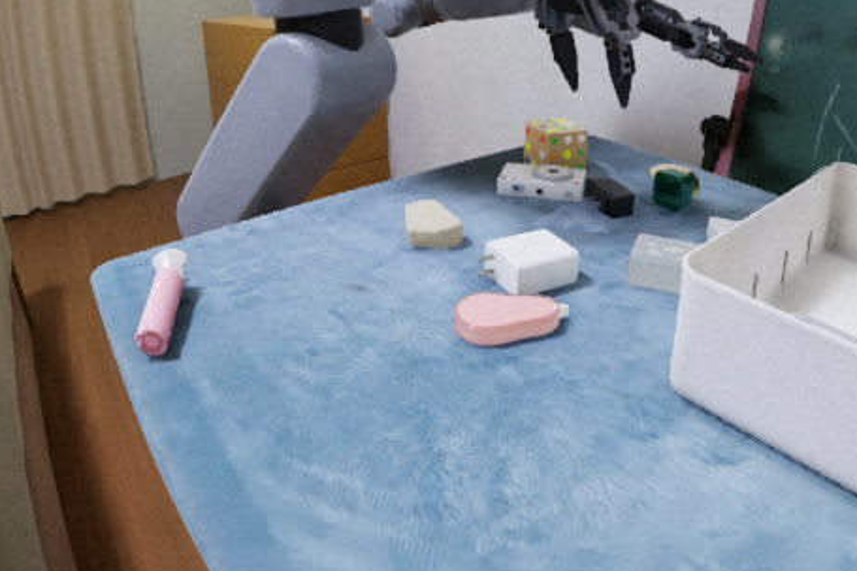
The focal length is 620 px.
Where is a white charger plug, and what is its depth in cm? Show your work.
Pixel: (520, 266)
Opposite edges: (485, 261), (578, 261)
Apparent span = 578 − 485 = 93 px
Actual span ≈ 7.4 cm
Distance from the camera = focal length × actual span / apparent span = 620 × 7.4 / 93 = 49.3 cm
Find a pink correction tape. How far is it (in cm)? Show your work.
Pixel: (539, 319)
Opposite edges: (454, 317), (560, 317)
Apparent span = 560 − 454 = 106 px
Actual span ≈ 7.4 cm
Distance from the camera = focal length × actual span / apparent span = 620 × 7.4 / 106 = 43.3 cm
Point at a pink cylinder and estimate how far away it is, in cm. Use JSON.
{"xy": [145, 336], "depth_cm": 39.1}
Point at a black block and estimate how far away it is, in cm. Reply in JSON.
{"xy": [598, 191], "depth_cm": 61.7}
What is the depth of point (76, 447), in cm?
119.6
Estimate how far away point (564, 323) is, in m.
0.438
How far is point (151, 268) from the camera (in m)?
0.519
